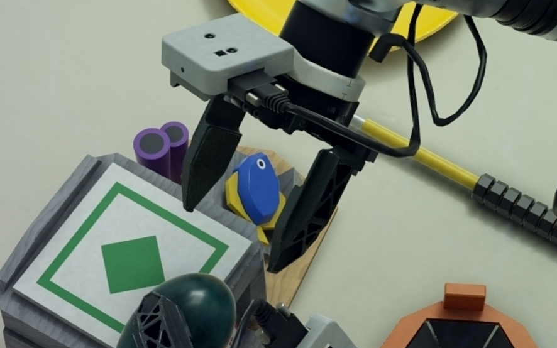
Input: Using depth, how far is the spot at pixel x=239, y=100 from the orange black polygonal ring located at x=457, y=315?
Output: That's roughly 0.26 m.
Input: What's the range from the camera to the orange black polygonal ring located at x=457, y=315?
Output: Somewhere near 1.33 m.
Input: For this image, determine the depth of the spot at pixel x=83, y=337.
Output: 1.24 m, roughly.
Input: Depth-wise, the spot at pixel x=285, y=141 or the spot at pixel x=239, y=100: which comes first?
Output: the spot at pixel x=239, y=100
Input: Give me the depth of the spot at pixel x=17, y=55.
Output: Roughly 1.47 m from the viewpoint.
